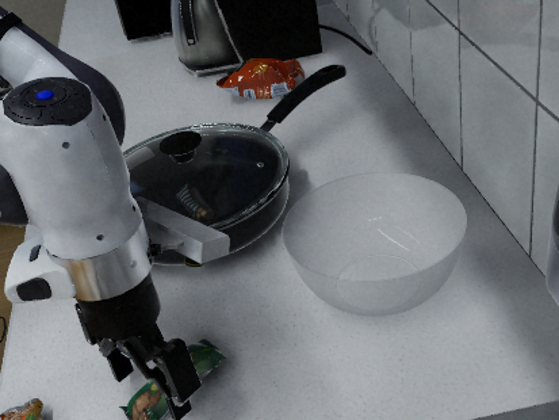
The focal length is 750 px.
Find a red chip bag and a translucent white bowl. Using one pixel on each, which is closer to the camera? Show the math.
Red chip bag: pixel (252, 75), depth ~ 128.8 cm
Translucent white bowl: pixel (379, 217), depth ~ 92.3 cm
Depths: 92.3 < 128.8
Closer: translucent white bowl
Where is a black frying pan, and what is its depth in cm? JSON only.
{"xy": [248, 229], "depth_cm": 94.8}
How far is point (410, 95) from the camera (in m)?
1.20
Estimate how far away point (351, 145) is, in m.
1.14
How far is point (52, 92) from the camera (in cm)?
58.0
